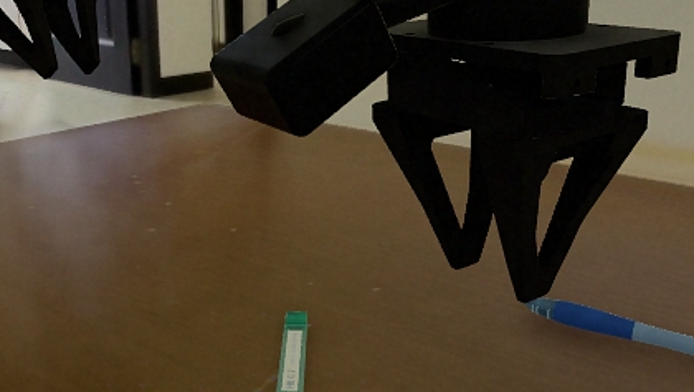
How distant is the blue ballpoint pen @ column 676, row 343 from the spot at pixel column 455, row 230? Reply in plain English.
In the real scene, the spot at pixel column 455, row 230 and the blue ballpoint pen @ column 676, row 343 are separated by 0.122 metres, point to point.
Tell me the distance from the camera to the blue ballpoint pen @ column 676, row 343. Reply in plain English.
The distance between the lens and the blue ballpoint pen @ column 676, row 343 is 0.339 metres.
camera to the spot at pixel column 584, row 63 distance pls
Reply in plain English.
The camera sees the spot at pixel column 584, row 63 at a depth of 0.220 metres.
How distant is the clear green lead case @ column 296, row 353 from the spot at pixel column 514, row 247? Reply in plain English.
The direct distance between the spot at pixel column 514, row 247 and the clear green lead case @ column 296, row 353 works out to 0.111 metres.
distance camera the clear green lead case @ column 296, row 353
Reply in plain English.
The clear green lead case @ column 296, row 353 lies at roughly 0.320 metres from the camera.
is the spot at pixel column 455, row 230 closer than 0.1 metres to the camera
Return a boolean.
False
